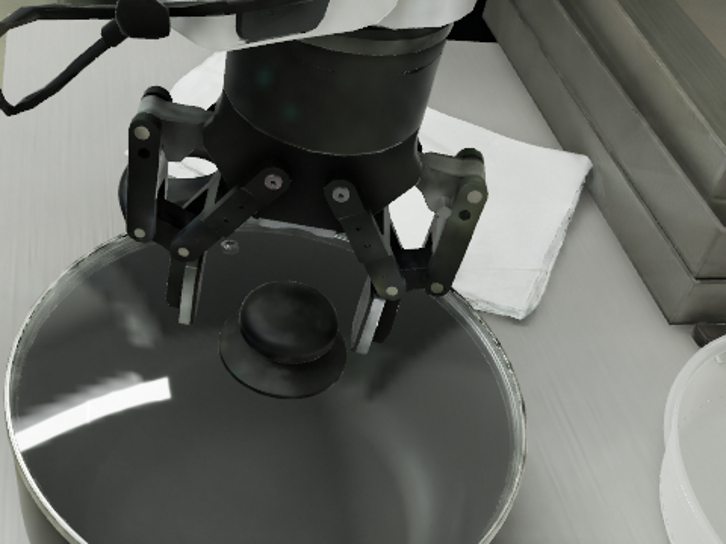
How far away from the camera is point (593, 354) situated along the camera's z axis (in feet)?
2.215

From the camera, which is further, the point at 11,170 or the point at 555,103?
the point at 555,103

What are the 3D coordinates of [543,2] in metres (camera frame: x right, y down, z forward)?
(0.167, -0.250, 0.898)

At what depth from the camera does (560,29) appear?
0.869m

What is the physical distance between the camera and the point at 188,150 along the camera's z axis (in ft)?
1.182

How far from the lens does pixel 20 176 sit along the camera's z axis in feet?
2.274

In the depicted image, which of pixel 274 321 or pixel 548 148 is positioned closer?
pixel 274 321

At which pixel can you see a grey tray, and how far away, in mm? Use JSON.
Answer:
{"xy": [617, 109], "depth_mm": 780}

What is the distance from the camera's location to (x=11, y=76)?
30.76 inches

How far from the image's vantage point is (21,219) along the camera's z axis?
660 millimetres

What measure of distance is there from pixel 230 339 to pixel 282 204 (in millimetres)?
91

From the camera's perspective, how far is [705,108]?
0.794 m

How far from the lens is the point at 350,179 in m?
0.355

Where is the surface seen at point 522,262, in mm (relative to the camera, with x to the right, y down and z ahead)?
(119, -7, 723)

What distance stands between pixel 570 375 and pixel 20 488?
37.5 centimetres

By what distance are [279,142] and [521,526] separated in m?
0.307

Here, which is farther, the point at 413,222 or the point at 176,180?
the point at 413,222

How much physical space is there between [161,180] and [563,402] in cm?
35.4
